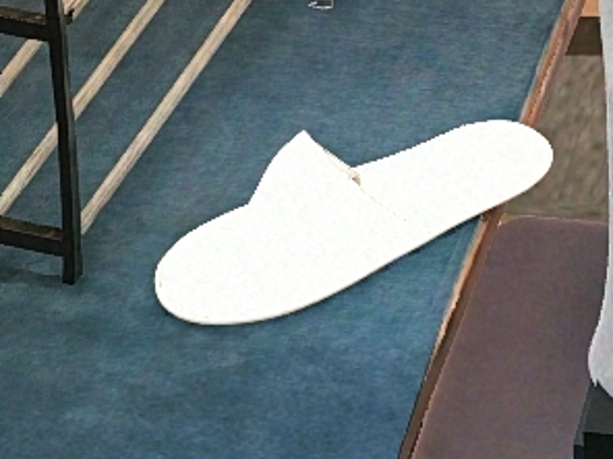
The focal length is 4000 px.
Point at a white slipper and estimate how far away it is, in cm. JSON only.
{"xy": [456, 176], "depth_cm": 265.7}
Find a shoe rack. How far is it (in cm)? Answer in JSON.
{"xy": [13, 234], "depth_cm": 257.6}
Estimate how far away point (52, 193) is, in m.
2.660
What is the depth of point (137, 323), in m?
2.556
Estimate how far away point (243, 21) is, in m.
2.805
